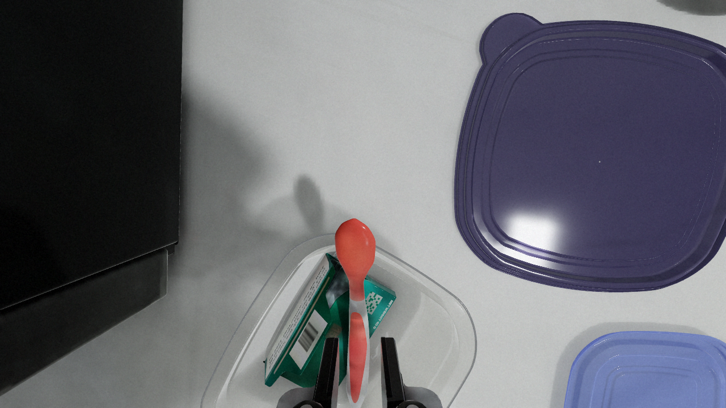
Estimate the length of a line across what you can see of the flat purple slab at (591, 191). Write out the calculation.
True size ≈ 16.9 cm
Edge pixels: (583, 290), (605, 20)
Size in the image = √((605 - 583)² + (290 - 20)²) = 271 px
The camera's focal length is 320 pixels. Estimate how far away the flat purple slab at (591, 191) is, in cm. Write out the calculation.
Distance = focal length × true size / size in the image = 320 × 16.9 / 271 = 20.0 cm
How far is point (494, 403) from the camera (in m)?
0.235
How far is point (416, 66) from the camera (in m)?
0.214
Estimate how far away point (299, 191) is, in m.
0.229
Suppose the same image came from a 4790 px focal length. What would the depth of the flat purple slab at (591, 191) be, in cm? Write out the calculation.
Distance = focal length × true size / size in the image = 4790 × 16.9 / 271 = 298.7 cm
